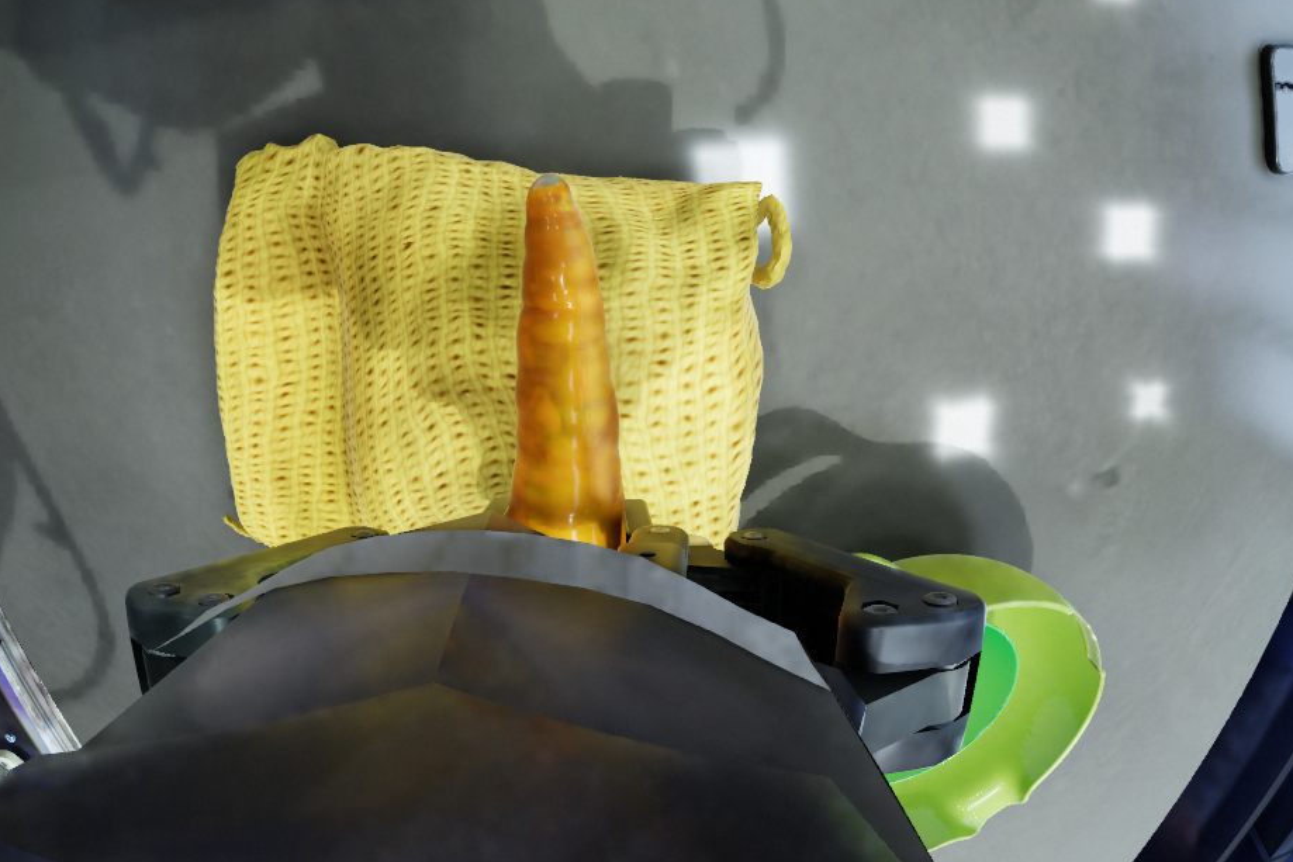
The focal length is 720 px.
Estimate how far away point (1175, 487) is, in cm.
33.0
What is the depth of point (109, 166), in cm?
24.2
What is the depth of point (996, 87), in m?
0.254
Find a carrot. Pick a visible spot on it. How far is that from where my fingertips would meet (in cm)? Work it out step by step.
Where the fingertips would meet: pixel (568, 536), depth ≈ 18.8 cm
Carrot: pixel (583, 488), depth ≈ 16.3 cm
Ahead = object depth - fingertip depth = 16.3 - 18.8 = -2.5 cm
Right of the fingertips ≈ 0.5 cm
Down from the fingertips ≈ -1.8 cm
Total distance = sqrt(ahead^2 + right^2 + down^2) = sqrt((-2.5)^2 + 0.5^2 + (-1.8)^2) = 3.1 cm
